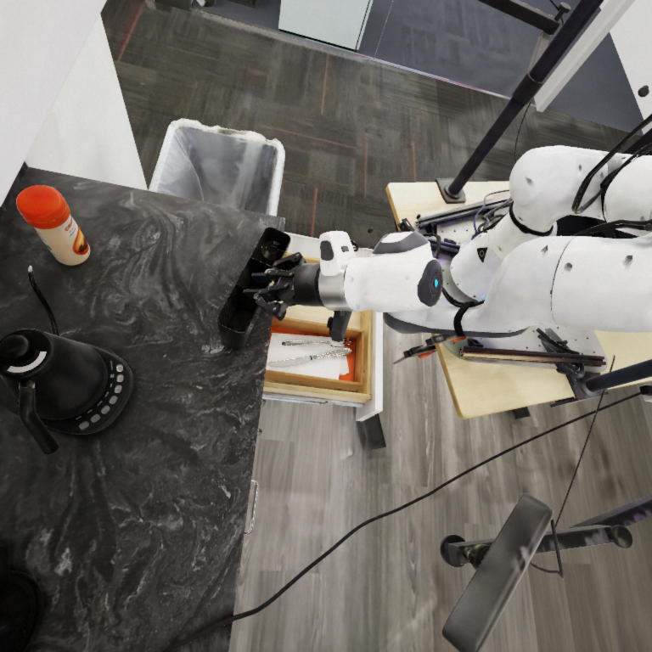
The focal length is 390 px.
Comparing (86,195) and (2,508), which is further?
(86,195)

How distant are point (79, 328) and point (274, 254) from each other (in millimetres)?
428

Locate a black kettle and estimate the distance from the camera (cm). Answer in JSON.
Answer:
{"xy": [68, 383], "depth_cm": 62.3}

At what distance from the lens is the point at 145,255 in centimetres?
88.1

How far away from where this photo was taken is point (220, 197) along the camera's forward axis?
1515 mm

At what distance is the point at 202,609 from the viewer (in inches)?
25.85

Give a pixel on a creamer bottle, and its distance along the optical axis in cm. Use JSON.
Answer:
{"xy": [69, 240], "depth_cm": 76.4}

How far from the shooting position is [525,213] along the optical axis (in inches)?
28.04

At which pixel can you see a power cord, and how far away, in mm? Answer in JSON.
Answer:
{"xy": [334, 548], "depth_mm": 871}

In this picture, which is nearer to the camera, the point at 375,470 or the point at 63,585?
the point at 63,585

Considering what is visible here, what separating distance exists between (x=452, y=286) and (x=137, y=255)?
0.769 metres

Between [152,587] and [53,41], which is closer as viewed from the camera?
[53,41]

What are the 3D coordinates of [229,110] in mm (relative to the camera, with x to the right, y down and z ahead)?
(-567, -1266, 2276)

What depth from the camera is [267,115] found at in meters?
2.332

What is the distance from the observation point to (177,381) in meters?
0.790

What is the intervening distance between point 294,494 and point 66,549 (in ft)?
3.300

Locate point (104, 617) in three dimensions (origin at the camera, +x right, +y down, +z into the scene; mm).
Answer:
(-357, 470, 624)

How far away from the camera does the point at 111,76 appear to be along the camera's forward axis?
50.25 inches

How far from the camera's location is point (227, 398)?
79.9 centimetres

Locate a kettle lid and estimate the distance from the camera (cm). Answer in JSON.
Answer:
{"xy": [22, 362], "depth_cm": 56.1}

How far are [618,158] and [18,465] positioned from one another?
3.774ft
